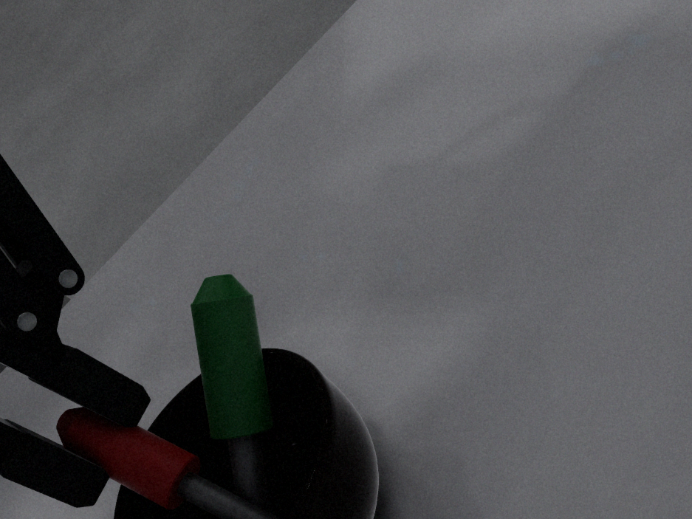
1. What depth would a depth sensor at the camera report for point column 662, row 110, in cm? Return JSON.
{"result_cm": 21.4}
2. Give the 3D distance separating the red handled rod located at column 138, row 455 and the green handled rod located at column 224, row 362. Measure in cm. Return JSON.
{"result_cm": 2.4}
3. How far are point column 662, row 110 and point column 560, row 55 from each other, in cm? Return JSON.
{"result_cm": 3.9}
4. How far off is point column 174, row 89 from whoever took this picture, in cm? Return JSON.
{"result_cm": 213.0}
